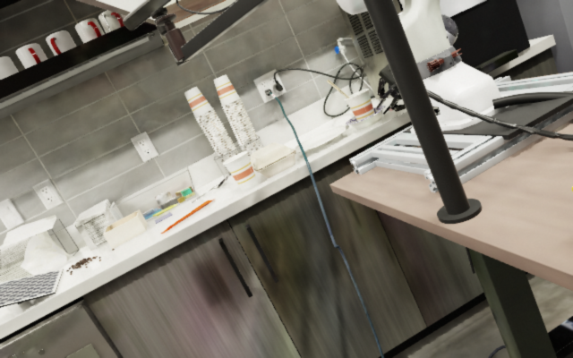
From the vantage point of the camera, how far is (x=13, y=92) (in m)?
1.327

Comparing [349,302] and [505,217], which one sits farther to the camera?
[349,302]

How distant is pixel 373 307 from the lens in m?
1.450

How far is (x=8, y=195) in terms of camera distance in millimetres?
1662

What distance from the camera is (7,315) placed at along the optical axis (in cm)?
122.2

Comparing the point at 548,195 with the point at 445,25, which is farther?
the point at 445,25

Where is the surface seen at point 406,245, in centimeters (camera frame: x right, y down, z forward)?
(42.7, 23.8, 144.5)

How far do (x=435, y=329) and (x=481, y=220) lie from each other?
1262mm

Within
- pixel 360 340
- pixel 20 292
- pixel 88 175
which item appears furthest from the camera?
pixel 88 175

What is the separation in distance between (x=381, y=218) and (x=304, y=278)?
0.338 m

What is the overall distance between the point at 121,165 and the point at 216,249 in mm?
724

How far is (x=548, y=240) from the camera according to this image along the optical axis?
1.422 feet

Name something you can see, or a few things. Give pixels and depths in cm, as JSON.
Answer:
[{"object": "beige takeout container", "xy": [285, 158], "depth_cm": 131.9}, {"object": "clear plastic bin", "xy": [150, 195], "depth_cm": 159.5}]

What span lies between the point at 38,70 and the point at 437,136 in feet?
4.364

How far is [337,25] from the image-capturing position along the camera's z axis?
6.140 ft

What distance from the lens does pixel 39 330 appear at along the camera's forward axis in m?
1.178

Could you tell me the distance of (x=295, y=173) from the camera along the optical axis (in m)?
1.294

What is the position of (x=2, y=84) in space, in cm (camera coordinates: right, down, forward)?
(-92.5, -30.7, 131.6)
